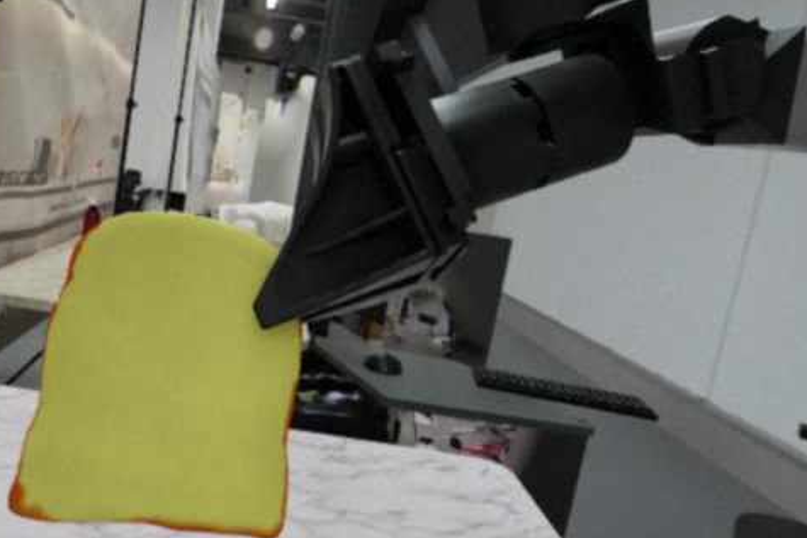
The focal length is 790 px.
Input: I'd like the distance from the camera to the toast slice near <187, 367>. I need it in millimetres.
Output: About 328 mm
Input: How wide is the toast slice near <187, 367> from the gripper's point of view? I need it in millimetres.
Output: About 104 mm
